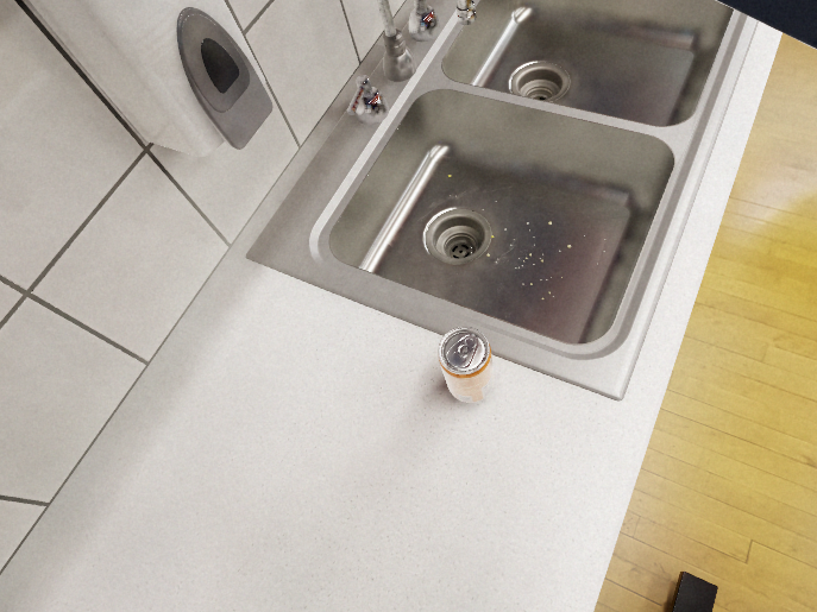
(1) How big is the wall-mounted dispenser at <207, 69> along its longest side?
Solution: Roughly 136 mm.
(2) What's the length of the vector from the orange can at <477, 374> to the wall-mounted dispenser at <207, 69>?
Solution: Roughly 405 mm.
(3) Say the depth of the orange can at <477, 374>.
Solution: Roughly 556 mm.
